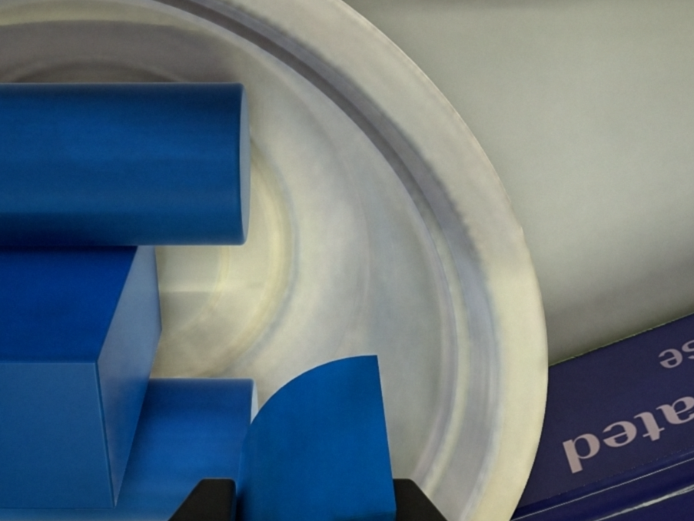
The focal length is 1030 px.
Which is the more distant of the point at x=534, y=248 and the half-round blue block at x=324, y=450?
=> point at x=534, y=248
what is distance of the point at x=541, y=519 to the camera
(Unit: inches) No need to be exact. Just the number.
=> 8
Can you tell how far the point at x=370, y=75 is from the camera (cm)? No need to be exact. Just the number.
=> 14
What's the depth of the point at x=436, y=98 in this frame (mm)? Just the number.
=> 141
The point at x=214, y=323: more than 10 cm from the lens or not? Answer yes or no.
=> Yes.
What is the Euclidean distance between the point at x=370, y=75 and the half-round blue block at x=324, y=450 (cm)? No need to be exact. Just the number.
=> 5
